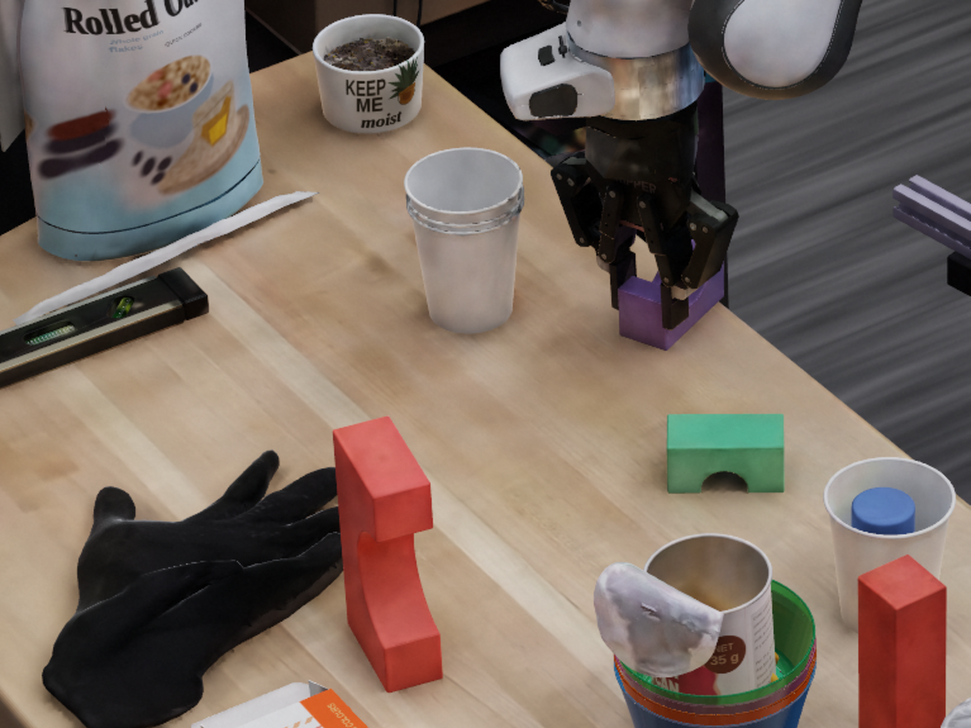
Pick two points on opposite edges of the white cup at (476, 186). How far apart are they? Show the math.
Real span: about 7.9 cm
Edges: (403, 186), (521, 186)
Apparent span = 521 - 403 = 118 px
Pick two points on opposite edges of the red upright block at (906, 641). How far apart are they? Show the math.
Real span: about 5.0 cm
Edges: (858, 641), (945, 641)
Apparent span = 945 - 858 = 87 px
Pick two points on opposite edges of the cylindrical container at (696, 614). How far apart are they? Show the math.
Real span: about 10.2 cm
Edges: (596, 619), (771, 612)
Apparent span = sqrt((771 - 596)^2 + (619 - 612)^2) = 175 px
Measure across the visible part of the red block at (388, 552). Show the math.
Real span: about 16.8 cm
Edges: (378, 417), (399, 689)
Apparent span = sqrt((399 - 378)^2 + (689 - 417)^2) = 273 px
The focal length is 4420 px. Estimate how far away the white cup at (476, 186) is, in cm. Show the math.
Depth = focal length * real span / apparent span = 4420 * 7.9 / 118 = 295.9 cm
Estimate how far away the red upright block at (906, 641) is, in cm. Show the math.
Depth = focal length * real span / apparent span = 4420 * 5.0 / 87 = 254.0 cm
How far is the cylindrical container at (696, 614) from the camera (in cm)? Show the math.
Depth = focal length * real span / apparent span = 4420 * 10.2 / 175 = 257.6 cm
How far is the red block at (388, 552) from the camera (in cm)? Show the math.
Depth = focal length * real span / apparent span = 4420 * 16.8 / 273 = 272.0 cm
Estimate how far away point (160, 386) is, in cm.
295.6
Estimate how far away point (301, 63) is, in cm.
327.7
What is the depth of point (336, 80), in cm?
316.8
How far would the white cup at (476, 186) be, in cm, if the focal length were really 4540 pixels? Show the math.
Depth = focal length * real span / apparent span = 4540 * 7.9 / 118 = 303.9 cm
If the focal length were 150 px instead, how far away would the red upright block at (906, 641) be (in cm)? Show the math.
Depth = focal length * real span / apparent span = 150 * 5.0 / 87 = 8.6 cm
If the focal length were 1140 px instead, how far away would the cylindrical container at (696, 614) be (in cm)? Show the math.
Depth = focal length * real span / apparent span = 1140 * 10.2 / 175 = 66.4 cm
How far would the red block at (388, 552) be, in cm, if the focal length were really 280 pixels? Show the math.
Depth = focal length * real span / apparent span = 280 * 16.8 / 273 = 17.2 cm
